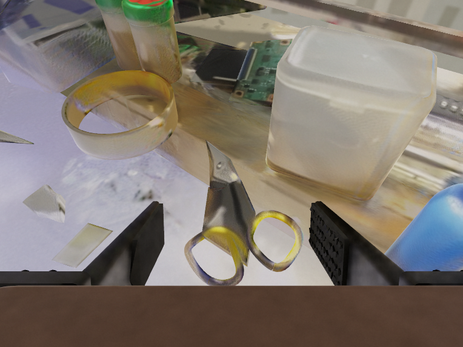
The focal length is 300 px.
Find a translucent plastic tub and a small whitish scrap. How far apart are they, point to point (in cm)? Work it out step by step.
Translucent plastic tub: pixel (372, 86), depth ~ 14.8 cm
Small whitish scrap: pixel (45, 203), depth ~ 19.2 cm
Offset across the image ~ 19.6 cm
Depth offset = 19.2 - 14.8 = 4.4 cm
Distance = sqrt(offset across the image**2 + depth offset**2) = sqrt(19.6**2 + 4.4**2) = 20.1 cm
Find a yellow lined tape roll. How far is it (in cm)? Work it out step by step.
Location: (134, 142)
Edge pixels: (67, 128), (175, 101)
Apparent span = sqrt((175 - 67)**2 + (128 - 101)**2) = 111 px
True span ~ 7.8 cm
Depth = focal length * true span / apparent span = 300 * 7.8 / 111 = 21.1 cm
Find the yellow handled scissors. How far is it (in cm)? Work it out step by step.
Location: (231, 233)
Edge pixels: (189, 264), (250, 200)
Apparent span = sqrt((250 - 189)**2 + (264 - 200)**2) = 88 px
True span ~ 5.1 cm
Depth = focal length * true span / apparent span = 300 * 5.1 / 88 = 17.4 cm
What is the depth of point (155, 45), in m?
0.246
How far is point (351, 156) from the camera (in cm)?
17.9
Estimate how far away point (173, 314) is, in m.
0.059
